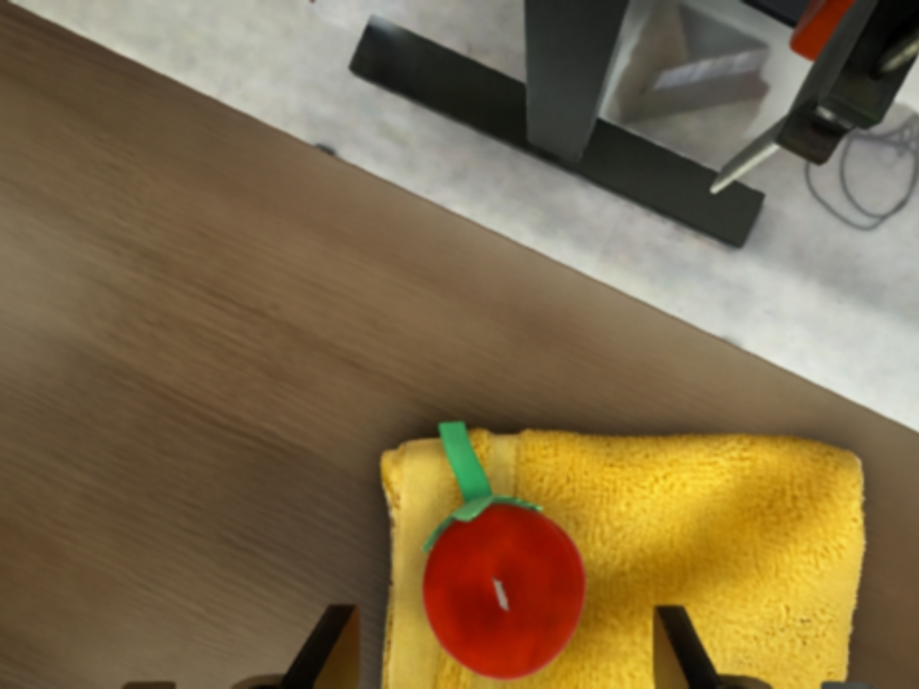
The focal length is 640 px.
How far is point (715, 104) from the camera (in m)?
0.924
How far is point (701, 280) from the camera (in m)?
0.940
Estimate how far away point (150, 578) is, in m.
0.248
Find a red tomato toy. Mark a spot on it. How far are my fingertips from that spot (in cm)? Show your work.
Where the fingertips would meet: at (507, 622), depth ≈ 17.2 cm
Red tomato toy: at (489, 573), depth ≈ 18.0 cm
Forward = object depth - fingertip depth = 18.0 - 17.2 = 0.8 cm
Right of the fingertips ≈ -0.5 cm
Down from the fingertips ≈ -1.0 cm
Distance = √(forward² + right² + down²) = √(0.8² + (-0.5)² + (-1.0)²) = 1.4 cm
